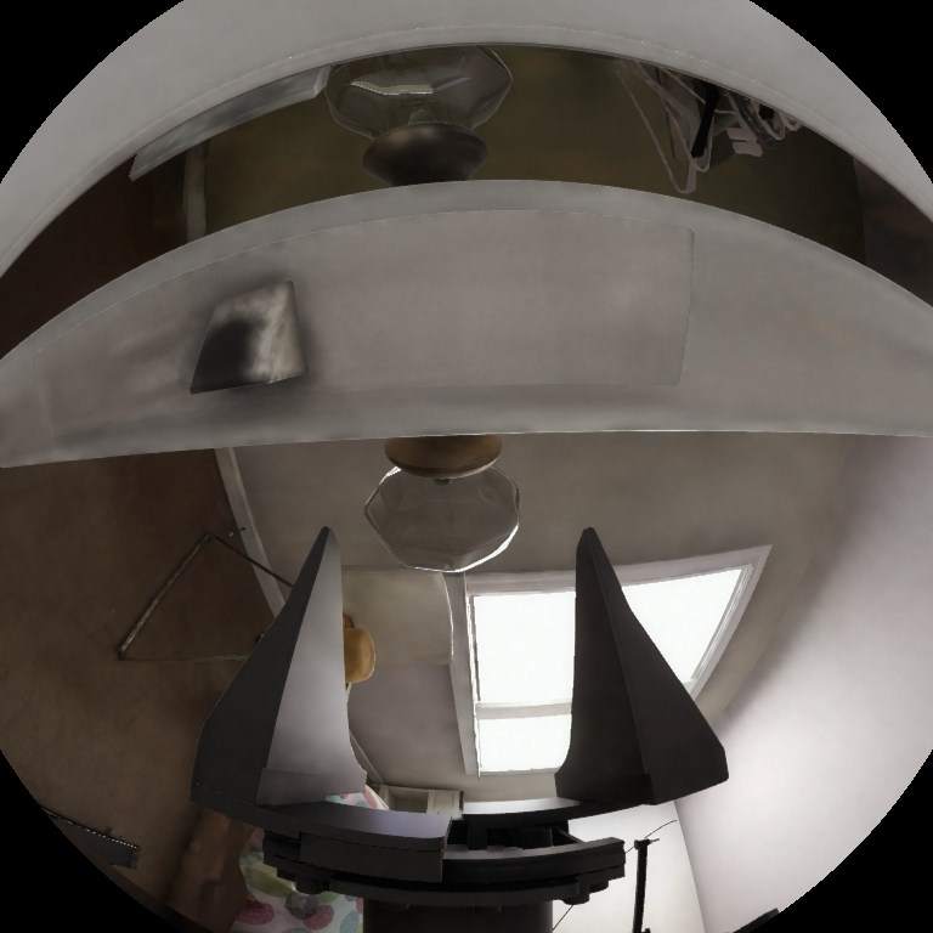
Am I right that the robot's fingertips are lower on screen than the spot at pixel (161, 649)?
no

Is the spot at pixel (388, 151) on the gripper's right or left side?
left

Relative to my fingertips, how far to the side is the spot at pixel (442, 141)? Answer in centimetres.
0.3 cm left

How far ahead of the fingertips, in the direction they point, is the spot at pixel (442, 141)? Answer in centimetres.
approximately 3.8 cm

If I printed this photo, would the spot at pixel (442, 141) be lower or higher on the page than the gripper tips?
higher

